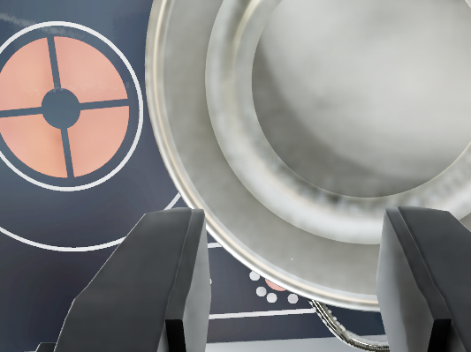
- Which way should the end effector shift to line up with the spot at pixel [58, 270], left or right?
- left
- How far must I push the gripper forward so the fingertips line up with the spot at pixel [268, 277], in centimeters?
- 1.6 cm
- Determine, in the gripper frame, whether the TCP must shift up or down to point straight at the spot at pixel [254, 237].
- down
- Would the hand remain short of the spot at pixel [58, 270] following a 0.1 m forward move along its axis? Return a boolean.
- false
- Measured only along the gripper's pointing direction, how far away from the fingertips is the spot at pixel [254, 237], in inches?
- 1.2 in
